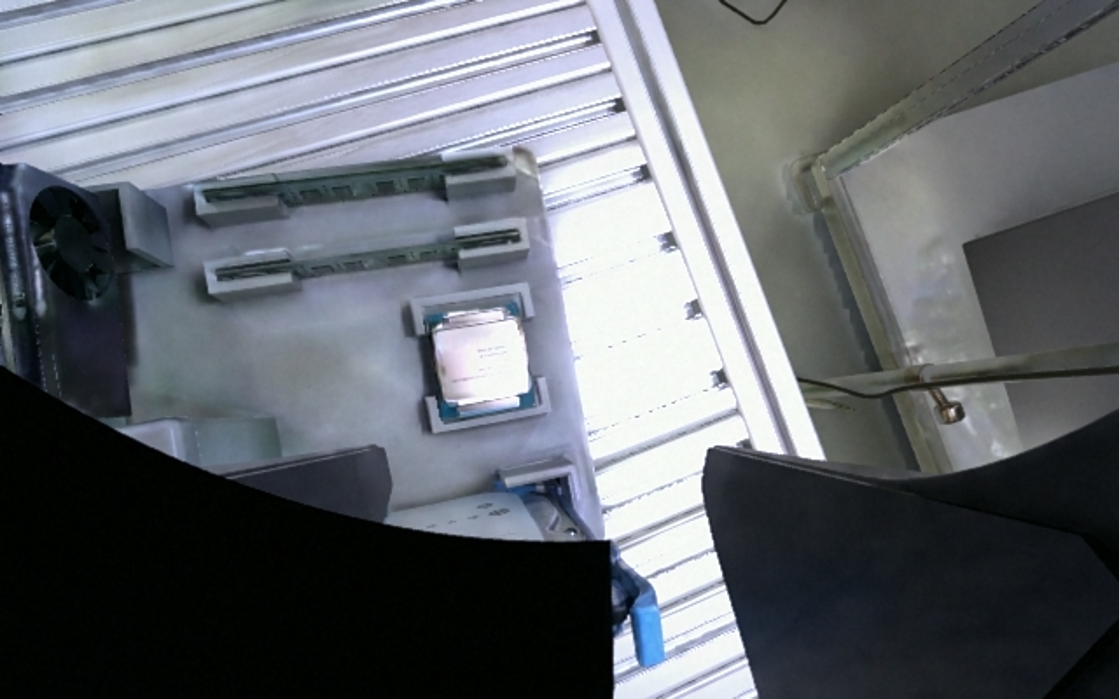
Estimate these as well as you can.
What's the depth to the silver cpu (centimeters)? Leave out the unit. 31.1
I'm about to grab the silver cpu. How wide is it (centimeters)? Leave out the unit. 4.4
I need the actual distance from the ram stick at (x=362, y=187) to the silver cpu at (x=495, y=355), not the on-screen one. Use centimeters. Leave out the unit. 10.1
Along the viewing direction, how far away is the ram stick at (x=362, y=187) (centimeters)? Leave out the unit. 30.8
